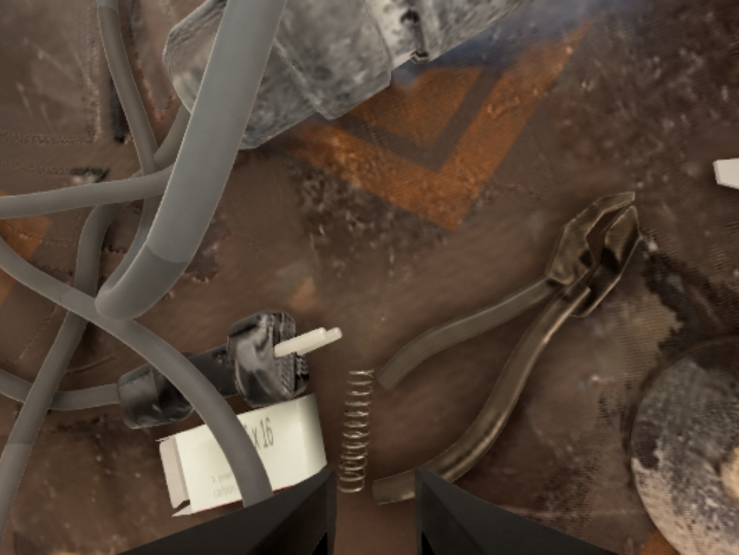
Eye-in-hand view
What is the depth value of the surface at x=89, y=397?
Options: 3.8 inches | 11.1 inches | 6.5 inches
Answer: 6.5 inches
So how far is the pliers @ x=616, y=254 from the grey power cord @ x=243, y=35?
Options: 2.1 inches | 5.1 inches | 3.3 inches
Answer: 5.1 inches
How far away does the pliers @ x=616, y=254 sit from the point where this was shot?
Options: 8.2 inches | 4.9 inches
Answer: 4.9 inches
